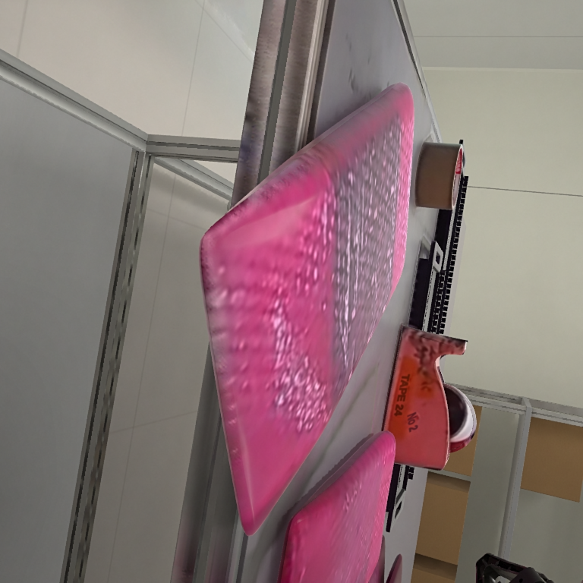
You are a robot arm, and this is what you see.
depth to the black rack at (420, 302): 93 cm
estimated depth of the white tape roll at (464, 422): 83 cm
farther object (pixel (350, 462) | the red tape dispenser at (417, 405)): The red tape dispenser at (417, 405)
